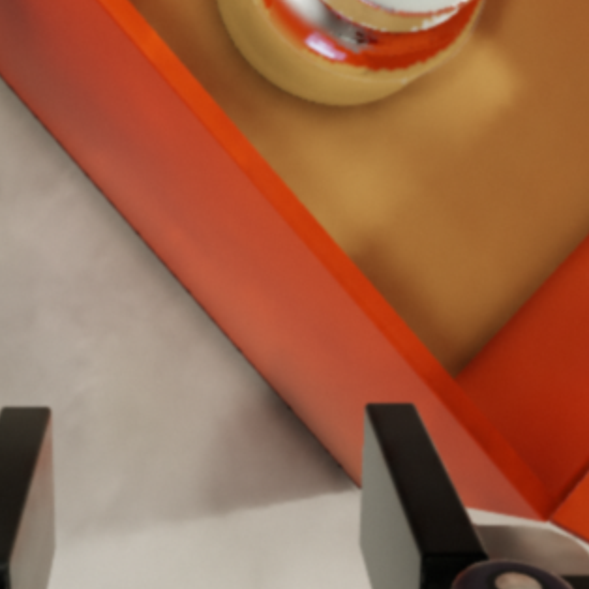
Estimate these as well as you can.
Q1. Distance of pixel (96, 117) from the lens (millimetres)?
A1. 275 mm

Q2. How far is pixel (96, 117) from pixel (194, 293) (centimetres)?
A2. 7.1 cm

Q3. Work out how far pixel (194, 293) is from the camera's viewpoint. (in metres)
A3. 0.323 m

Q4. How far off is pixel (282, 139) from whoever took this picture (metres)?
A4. 0.340 m

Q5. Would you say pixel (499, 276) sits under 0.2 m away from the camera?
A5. No

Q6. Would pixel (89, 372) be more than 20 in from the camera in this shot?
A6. No

